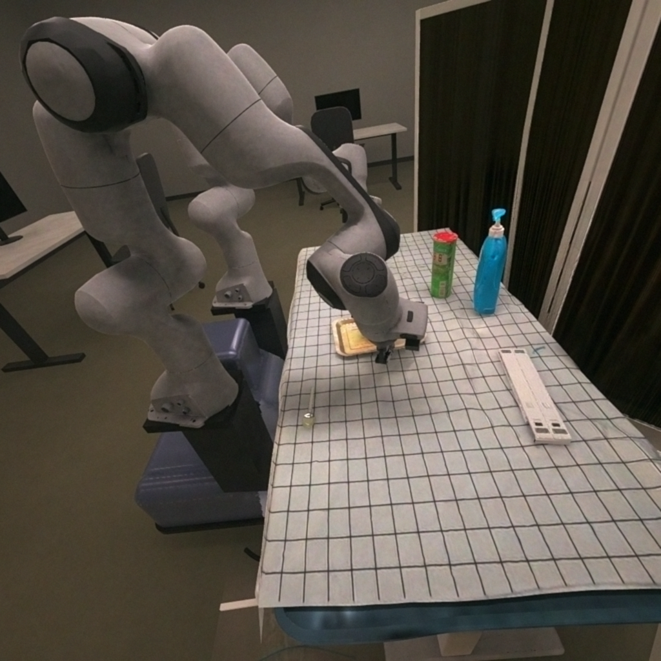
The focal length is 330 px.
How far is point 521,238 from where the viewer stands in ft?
4.630

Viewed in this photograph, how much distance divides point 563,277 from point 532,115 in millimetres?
626

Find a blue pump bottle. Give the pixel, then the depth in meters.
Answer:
(490, 263), 0.862 meters

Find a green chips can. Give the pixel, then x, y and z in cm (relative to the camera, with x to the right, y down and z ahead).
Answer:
(445, 277), at (35.9, -16.6, 101.6)

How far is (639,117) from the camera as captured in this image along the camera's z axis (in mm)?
800

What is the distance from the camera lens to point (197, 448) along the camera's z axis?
0.857 m

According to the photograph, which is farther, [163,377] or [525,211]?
[525,211]

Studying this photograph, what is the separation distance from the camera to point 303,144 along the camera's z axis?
453 millimetres

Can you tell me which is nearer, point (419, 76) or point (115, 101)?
point (115, 101)

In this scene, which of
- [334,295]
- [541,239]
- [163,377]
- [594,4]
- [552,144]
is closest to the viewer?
[334,295]

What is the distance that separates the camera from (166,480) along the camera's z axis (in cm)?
106.0

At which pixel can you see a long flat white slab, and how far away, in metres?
(533,390), 0.708 metres

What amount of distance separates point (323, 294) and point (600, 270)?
3.242ft

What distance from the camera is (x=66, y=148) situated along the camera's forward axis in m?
0.434

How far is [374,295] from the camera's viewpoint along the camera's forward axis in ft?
1.522

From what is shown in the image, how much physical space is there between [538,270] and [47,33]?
1410 mm

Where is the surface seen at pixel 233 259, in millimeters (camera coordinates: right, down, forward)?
(-321, -235, 1085)

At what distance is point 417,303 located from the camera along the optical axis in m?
0.588

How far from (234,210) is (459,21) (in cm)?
110.4

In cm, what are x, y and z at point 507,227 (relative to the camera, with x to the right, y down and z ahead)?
(83.9, -48.8, 154.3)
